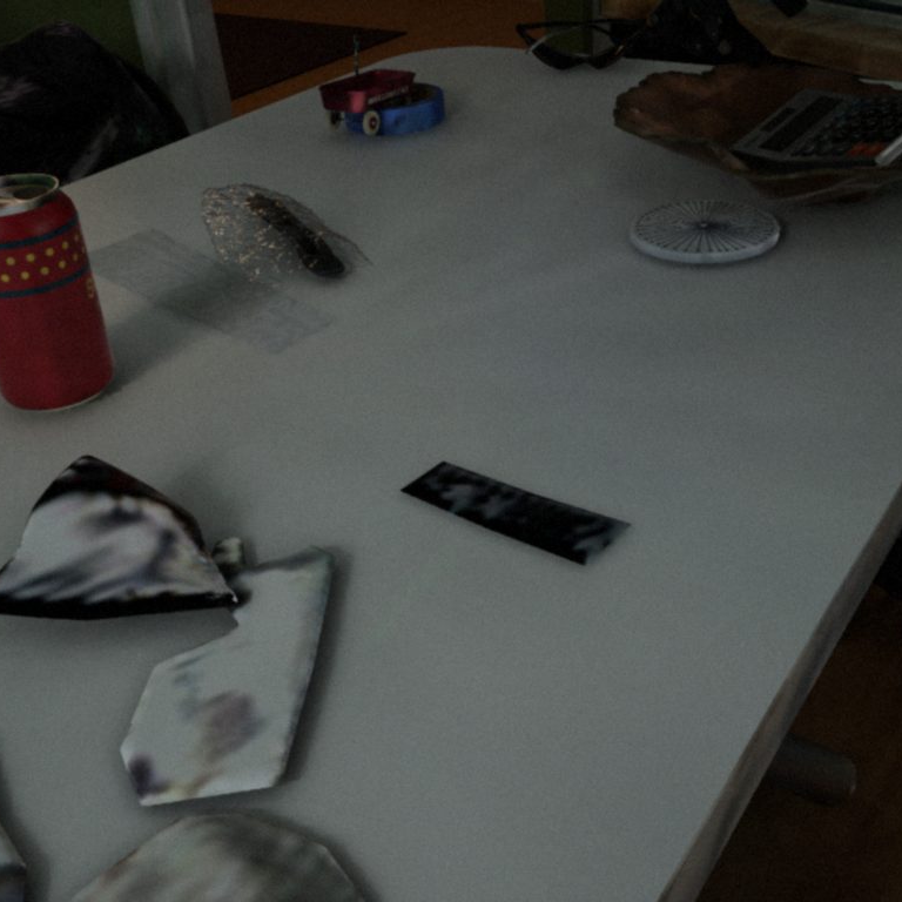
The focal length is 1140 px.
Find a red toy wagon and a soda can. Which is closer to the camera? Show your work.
Red toy wagon: at (368, 98), depth ≈ 102.2 cm
Soda can: at (35, 297), depth ≈ 60.6 cm
Compare the depths: 60.6 < 102.2
Closer: soda can
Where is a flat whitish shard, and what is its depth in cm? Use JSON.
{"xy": [209, 746], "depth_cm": 41.1}
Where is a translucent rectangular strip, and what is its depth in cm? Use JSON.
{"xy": [179, 269], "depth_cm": 81.0}
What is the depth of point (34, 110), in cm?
137.3
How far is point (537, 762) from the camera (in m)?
0.405
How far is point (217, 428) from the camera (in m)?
0.621
